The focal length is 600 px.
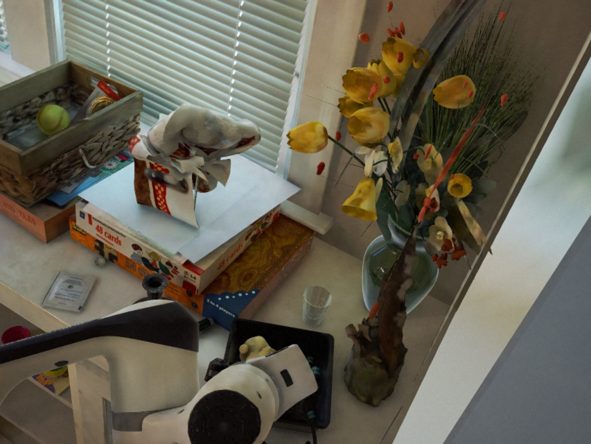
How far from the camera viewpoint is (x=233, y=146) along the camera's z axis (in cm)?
105.0

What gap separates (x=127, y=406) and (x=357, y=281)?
62.4cm

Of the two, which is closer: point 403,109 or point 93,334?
point 93,334

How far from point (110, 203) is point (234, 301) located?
0.28m

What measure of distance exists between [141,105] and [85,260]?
0.34m

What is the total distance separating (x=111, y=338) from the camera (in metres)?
0.63

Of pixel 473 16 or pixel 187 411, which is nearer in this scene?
pixel 187 411

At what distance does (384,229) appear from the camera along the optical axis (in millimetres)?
1007

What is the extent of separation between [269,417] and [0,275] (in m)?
0.64

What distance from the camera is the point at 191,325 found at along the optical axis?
658 mm

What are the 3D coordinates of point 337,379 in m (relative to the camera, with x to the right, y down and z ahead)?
(0.069, 0.262, 0.991)

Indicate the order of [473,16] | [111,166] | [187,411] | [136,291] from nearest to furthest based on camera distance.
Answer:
[187,411] → [473,16] → [136,291] → [111,166]

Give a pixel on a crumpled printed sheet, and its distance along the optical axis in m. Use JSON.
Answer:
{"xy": [182, 148], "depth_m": 0.983}

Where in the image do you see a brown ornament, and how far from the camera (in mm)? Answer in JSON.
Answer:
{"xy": [376, 372], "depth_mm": 926}

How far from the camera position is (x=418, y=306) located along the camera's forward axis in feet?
3.75

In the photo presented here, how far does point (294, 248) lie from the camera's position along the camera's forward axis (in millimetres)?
1132

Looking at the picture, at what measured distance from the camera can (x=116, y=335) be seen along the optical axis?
24.64 inches

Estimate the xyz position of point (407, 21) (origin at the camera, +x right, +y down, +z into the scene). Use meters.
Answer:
(0.173, -0.309, 0.914)

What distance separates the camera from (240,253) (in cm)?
109.6
